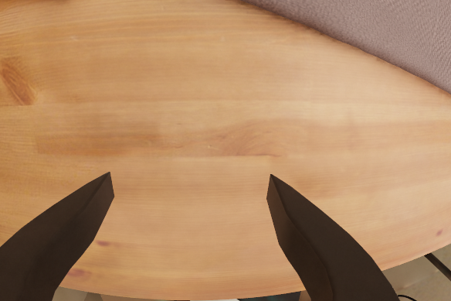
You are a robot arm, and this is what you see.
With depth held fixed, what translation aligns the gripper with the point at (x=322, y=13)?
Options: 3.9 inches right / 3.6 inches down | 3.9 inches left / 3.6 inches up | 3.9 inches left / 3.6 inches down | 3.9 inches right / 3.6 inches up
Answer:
3.9 inches right / 3.6 inches up
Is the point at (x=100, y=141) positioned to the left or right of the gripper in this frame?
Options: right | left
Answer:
left
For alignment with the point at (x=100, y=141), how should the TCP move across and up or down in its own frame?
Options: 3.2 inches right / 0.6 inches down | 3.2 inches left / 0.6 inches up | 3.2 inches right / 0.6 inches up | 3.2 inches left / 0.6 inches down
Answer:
3.2 inches left / 0.6 inches down
